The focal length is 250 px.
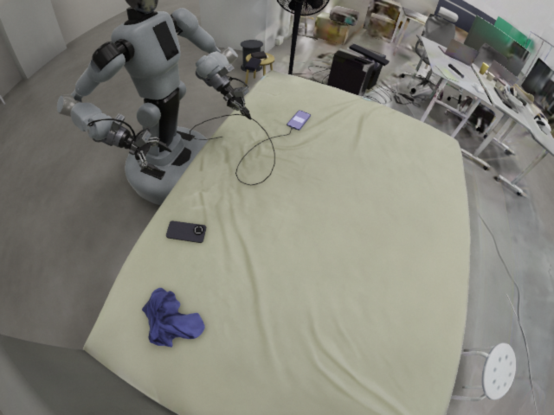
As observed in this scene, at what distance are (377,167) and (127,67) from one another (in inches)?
50.24

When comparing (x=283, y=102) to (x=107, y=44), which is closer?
(x=107, y=44)

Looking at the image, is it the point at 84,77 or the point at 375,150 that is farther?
the point at 375,150

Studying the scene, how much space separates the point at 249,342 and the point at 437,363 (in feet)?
2.558

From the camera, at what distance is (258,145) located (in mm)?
1235

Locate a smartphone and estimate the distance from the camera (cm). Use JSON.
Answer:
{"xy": [299, 124], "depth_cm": 132.2}

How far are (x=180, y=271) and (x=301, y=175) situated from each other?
2.225 ft

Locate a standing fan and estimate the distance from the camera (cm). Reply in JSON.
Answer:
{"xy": [298, 12], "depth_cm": 159.7}

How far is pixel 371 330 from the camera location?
81.1cm

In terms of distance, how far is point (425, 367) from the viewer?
0.728 meters

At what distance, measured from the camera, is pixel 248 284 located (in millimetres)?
879

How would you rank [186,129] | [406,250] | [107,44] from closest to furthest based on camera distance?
1. [107,44]
2. [406,250]
3. [186,129]

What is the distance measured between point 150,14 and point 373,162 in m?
1.264

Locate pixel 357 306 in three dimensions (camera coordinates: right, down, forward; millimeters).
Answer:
(303, 376, 858)

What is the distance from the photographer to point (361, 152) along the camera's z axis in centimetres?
126.3

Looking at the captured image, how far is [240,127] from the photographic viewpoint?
51.23 inches

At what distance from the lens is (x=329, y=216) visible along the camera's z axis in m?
1.049

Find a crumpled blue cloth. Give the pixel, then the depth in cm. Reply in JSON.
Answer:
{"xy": [167, 320], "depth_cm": 72.8}

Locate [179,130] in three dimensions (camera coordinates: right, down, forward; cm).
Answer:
(-67.1, -53.4, 156.7)

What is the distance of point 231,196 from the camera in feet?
3.505
